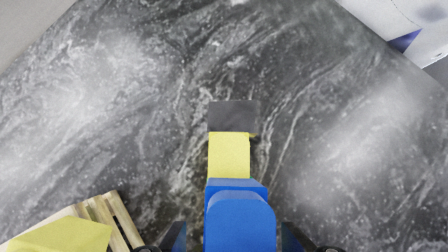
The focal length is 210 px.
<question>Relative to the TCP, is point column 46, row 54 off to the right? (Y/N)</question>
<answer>N</answer>
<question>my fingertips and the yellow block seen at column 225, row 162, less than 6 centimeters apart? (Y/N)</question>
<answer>Y</answer>
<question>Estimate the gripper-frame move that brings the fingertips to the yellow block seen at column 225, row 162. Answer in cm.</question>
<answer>0.4 centimeters left, then 4.1 centimeters up, then 1.8 centimeters forward</answer>
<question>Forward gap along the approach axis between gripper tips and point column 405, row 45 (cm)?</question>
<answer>6.9 centimeters</answer>
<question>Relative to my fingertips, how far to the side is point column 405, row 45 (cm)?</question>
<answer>17.0 centimeters right</answer>
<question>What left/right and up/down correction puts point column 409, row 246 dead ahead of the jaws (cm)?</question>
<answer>16.2 centimeters right, then 3.7 centimeters down</answer>
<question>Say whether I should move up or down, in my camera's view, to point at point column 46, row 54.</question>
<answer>up</answer>
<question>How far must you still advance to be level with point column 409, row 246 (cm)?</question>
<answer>7.6 centimeters</answer>
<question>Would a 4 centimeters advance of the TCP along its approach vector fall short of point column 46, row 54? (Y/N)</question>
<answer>Y</answer>
